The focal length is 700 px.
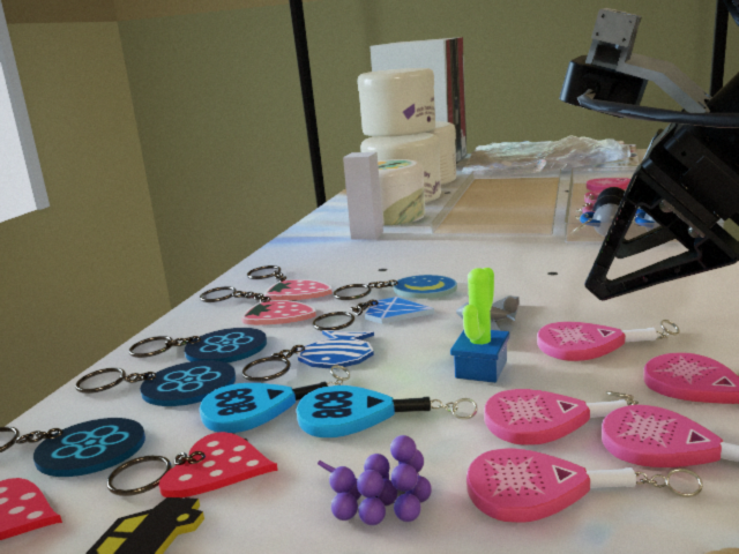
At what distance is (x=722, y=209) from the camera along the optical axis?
348 mm

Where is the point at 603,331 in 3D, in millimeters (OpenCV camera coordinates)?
(142, 33, 426)

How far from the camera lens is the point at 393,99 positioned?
0.800 metres

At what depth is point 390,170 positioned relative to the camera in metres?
0.701

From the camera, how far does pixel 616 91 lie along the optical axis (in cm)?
38.8

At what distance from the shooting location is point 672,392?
0.357 m

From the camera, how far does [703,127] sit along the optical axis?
1.210 ft

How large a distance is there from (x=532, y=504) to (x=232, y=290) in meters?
0.346

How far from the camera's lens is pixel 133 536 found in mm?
285

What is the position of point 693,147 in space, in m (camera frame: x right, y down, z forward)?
(0.159, -0.064, 0.344)

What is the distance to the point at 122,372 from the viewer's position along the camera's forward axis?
43.3 centimetres

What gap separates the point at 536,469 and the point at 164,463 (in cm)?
17.4

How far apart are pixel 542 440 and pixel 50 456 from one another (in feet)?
0.787

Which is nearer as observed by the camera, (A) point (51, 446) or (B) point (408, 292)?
(A) point (51, 446)

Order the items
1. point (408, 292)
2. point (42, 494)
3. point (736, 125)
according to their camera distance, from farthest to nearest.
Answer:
point (408, 292), point (42, 494), point (736, 125)

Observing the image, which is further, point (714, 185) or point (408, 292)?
point (408, 292)

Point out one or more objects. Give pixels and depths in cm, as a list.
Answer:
- pink paddle keychain (580, 338): 41.8 cm
- tall grey box (360, 186): 66.2 cm
- blue round emblem keychain (109, 436): 36.1 cm
- red polka-dot keychain (206, 456): 33.6 cm

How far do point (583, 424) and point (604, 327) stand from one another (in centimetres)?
10.5
